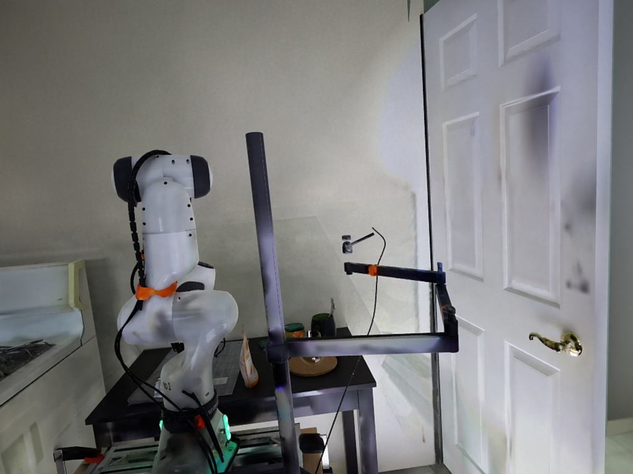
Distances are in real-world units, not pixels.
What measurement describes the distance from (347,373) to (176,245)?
0.781 meters

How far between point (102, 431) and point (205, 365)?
60.9 cm

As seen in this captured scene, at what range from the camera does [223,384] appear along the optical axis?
1.270 meters

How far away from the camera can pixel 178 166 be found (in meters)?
0.854

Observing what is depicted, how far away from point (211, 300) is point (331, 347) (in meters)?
0.317

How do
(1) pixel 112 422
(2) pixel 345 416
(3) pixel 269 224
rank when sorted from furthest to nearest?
(2) pixel 345 416 > (1) pixel 112 422 > (3) pixel 269 224

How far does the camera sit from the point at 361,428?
48.77 inches

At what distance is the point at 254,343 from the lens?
1.604 meters

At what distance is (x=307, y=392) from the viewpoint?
3.911ft

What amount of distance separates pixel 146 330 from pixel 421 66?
146.1cm

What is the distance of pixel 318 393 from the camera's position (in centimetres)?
119.6

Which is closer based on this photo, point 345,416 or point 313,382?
point 313,382

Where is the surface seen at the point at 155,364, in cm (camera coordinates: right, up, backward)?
(-63.3, -50.2, -147.8)

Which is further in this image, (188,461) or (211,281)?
(211,281)

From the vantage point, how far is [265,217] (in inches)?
23.88

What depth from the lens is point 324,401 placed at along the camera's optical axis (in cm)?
121.5

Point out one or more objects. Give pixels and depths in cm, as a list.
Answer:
- dried fruit bag [245, 357]: 121.6 cm

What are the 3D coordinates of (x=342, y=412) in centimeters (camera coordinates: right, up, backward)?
(11.8, -79.2, -169.5)
